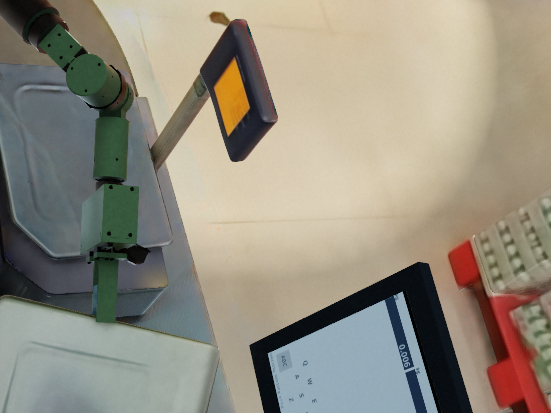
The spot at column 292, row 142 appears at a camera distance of 2.8 m.
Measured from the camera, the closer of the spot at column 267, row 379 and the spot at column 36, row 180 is the spot at column 267, row 379.
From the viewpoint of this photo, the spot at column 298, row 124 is 2.9 m away.
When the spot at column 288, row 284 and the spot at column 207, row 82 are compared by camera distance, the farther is the spot at column 288, row 284.
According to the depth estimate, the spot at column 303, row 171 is 2.8 m from the camera.
